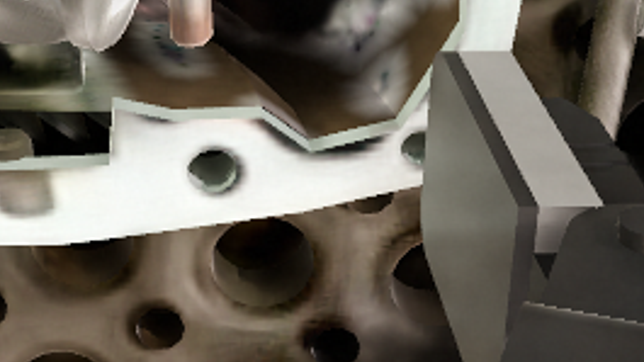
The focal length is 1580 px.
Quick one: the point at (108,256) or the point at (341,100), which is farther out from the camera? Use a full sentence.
From the camera's viewpoint, the farther of the point at (341,100) and the point at (108,256) is the point at (108,256).

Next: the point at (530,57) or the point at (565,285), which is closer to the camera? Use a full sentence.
Comparing the point at (530,57) and the point at (565,285), the smaller distance from the camera belongs to the point at (565,285).

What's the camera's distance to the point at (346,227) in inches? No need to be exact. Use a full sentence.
Along the camera's viewing axis, the point at (346,227) is 12 inches out.

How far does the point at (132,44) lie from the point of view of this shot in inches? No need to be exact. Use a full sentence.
The camera is separated from the point at (132,44) by 10 inches.

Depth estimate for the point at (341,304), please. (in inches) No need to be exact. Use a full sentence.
The point at (341,304) has a depth from the camera of 12 inches.

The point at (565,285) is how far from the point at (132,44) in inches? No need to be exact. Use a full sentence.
The point at (132,44) and the point at (565,285) are 6 inches apart.

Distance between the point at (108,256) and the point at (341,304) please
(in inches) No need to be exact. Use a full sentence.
The segment joining the point at (108,256) and the point at (341,304) has a length of 2 inches.

